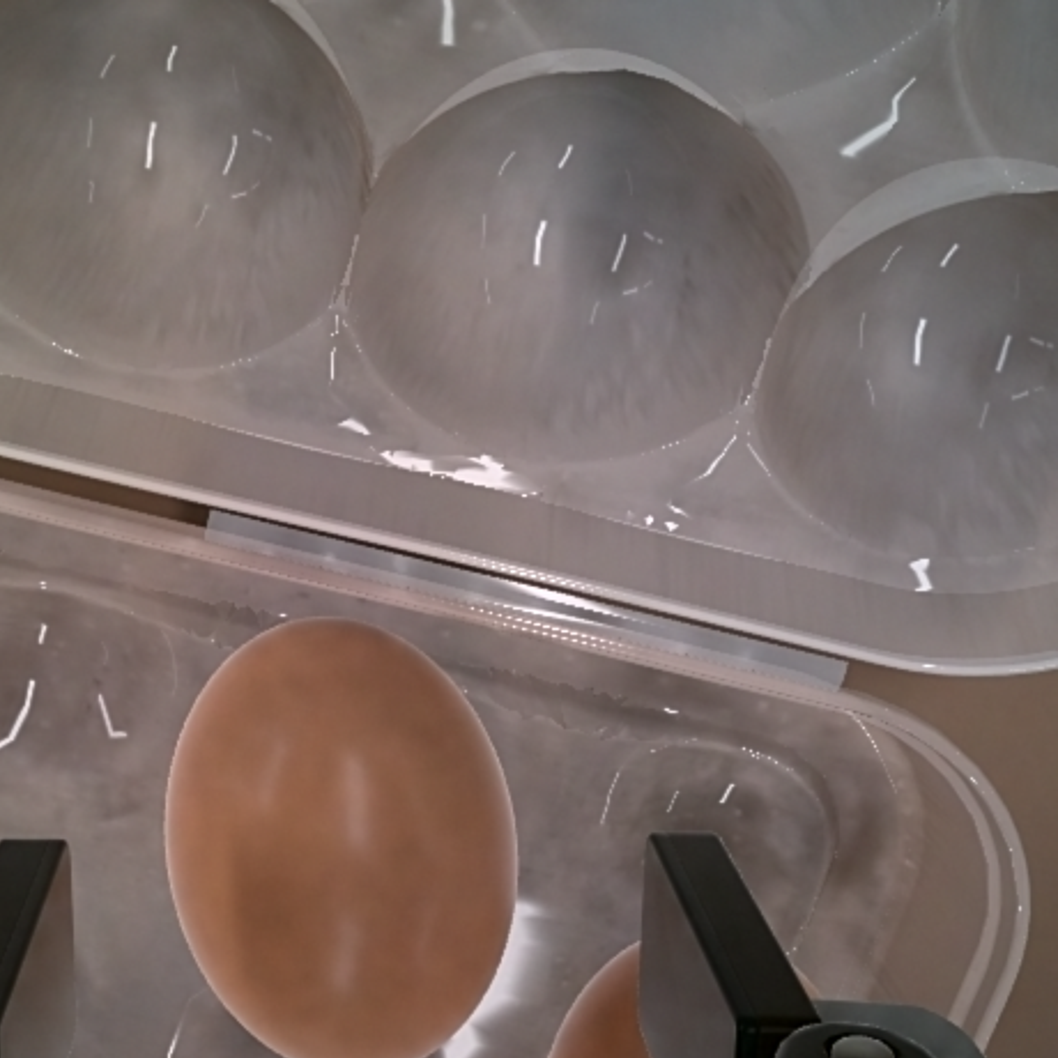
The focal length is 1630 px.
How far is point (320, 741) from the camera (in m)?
0.180
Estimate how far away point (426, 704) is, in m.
0.186
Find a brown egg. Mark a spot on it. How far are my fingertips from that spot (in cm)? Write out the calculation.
Where the fingertips would meet: at (356, 925), depth ≈ 16.7 cm
Brown egg: at (320, 861), depth ≈ 17.9 cm
Forward = object depth - fingertip depth = 17.9 - 16.7 = 1.2 cm
Right of the fingertips ≈ -0.4 cm
Down from the fingertips ≈ -0.4 cm
Total distance = √(forward² + right² + down²) = √(1.2² + (-0.4)² + (-0.4)²) = 1.3 cm
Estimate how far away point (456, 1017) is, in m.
0.194
